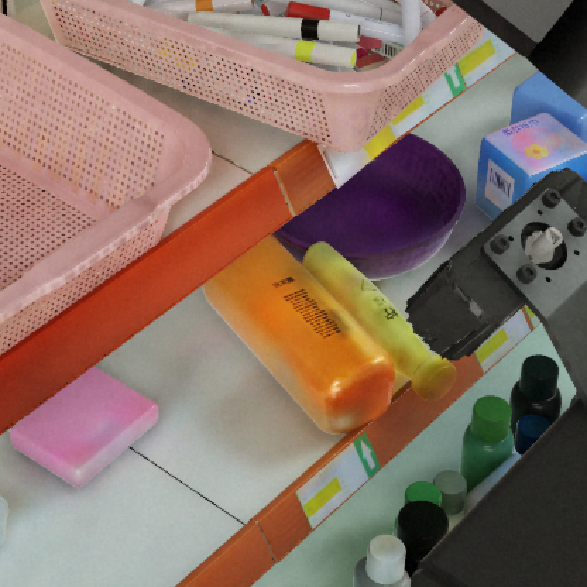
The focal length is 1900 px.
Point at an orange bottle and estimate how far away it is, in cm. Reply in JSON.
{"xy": [323, 333], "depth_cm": 166.1}
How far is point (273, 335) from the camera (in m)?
1.680
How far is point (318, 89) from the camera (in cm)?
129.3
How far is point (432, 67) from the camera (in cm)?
140.5
